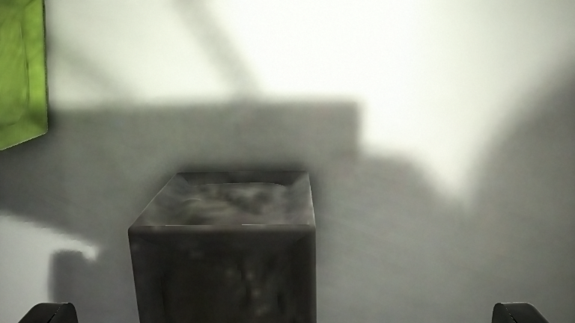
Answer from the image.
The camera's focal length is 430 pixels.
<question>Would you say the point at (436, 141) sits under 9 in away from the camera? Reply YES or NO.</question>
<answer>YES</answer>
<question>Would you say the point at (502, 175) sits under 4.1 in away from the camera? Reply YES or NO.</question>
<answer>NO</answer>
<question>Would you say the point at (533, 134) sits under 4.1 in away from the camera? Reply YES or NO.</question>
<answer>NO</answer>
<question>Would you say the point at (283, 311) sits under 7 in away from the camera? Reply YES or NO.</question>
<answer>YES</answer>
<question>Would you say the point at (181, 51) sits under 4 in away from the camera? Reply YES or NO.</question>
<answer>NO</answer>
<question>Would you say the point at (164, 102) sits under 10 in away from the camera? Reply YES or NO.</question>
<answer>YES</answer>
